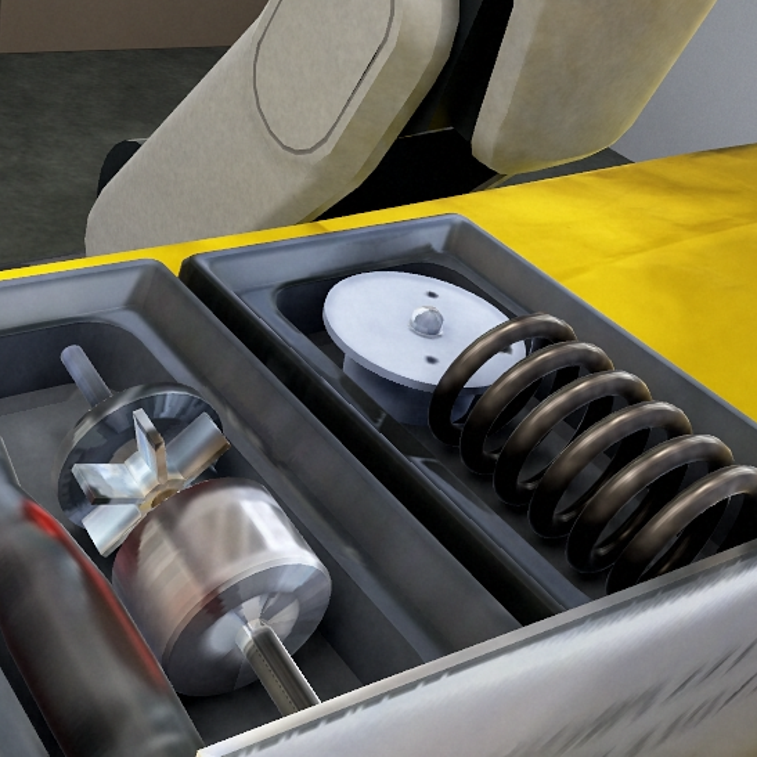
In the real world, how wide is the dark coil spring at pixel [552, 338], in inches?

2.0

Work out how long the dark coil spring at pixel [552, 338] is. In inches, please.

3.4

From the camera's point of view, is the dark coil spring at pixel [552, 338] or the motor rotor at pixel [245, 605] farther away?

dark coil spring

